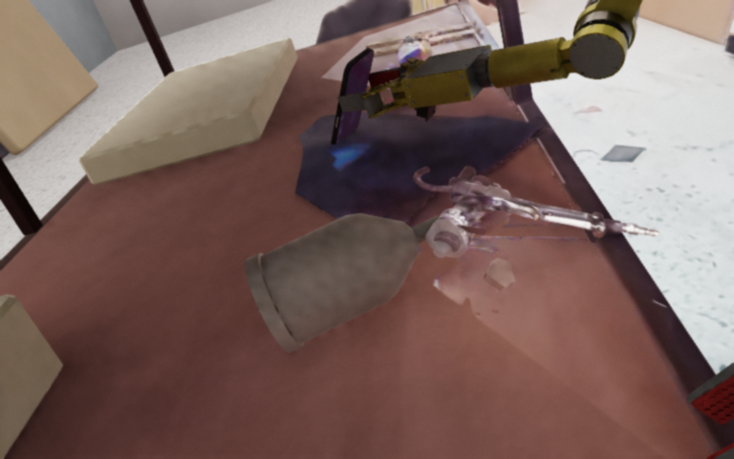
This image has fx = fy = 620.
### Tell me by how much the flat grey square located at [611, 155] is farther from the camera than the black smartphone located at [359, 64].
0.874 meters.

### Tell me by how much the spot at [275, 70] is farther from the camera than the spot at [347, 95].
0.522 meters.

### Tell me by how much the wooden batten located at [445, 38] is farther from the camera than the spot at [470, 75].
0.592 meters.

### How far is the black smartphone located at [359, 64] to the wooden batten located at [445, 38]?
0.550 meters.

